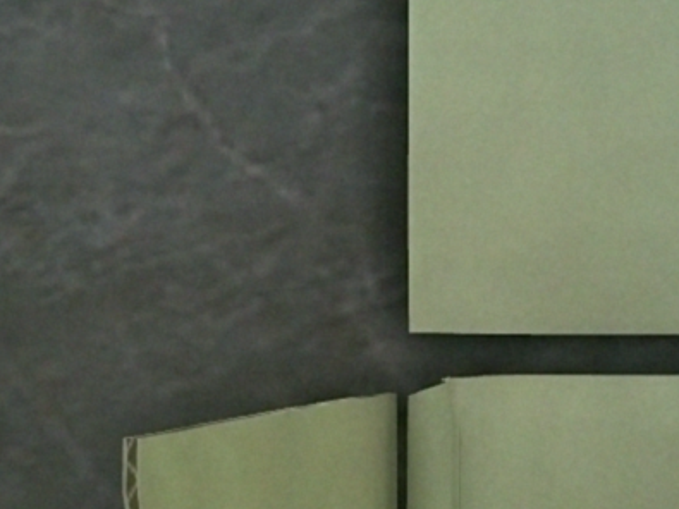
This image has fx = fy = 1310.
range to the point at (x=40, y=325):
11 cm
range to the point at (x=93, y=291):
11 cm
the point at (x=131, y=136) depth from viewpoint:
11 cm
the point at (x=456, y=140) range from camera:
10 cm
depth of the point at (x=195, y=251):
11 cm
